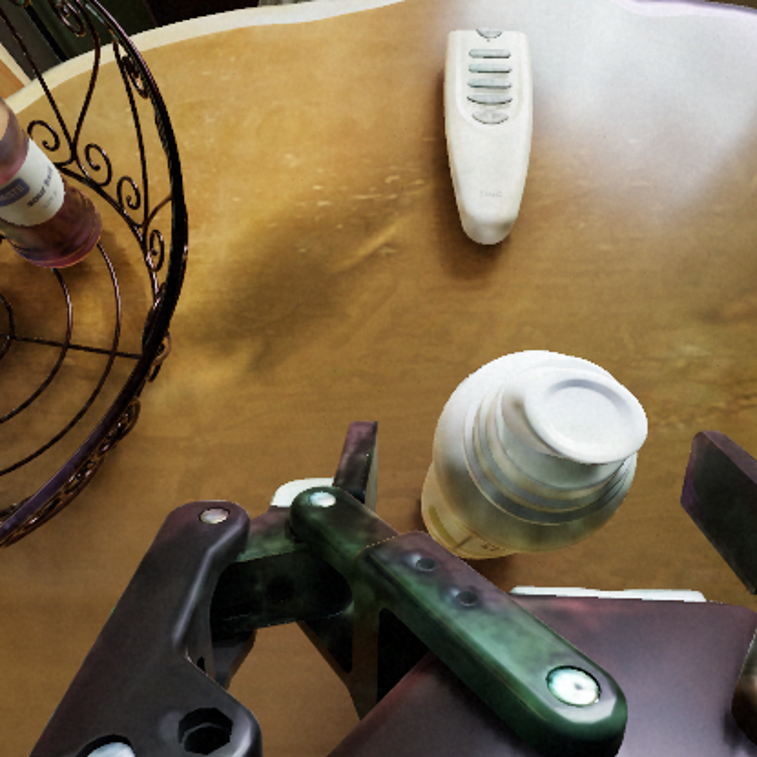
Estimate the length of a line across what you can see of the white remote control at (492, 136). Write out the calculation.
Physical size: about 4.6 cm
Endpoints: (447, 136), (530, 136)
Apparent size = 530 - 447 = 83 px
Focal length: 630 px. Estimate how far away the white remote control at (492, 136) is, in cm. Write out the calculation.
Distance from the camera = focal length * physical size / apparent size = 630 * 4.6 / 83 = 34.9 cm
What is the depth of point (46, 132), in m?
0.38
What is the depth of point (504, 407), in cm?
13.1
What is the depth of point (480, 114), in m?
0.35
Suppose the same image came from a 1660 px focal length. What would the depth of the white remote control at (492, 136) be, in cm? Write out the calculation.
Distance from the camera = focal length * physical size / apparent size = 1660 * 4.6 / 83 = 92.0 cm
